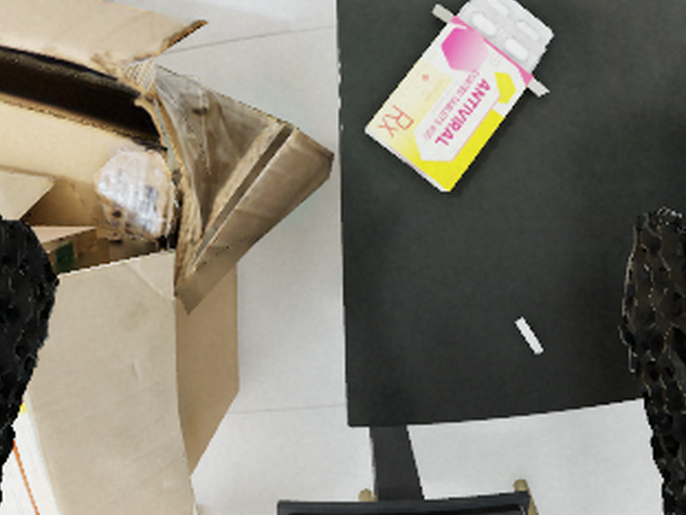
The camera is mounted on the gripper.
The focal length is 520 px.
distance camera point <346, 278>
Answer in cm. Approximately 38.3 cm.
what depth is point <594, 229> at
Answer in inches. 14.8 in, roughly.
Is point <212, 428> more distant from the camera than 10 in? yes
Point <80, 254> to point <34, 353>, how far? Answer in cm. ~26.7 cm
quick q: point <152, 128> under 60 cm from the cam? yes
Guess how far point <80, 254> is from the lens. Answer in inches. The depth is 12.1 in.
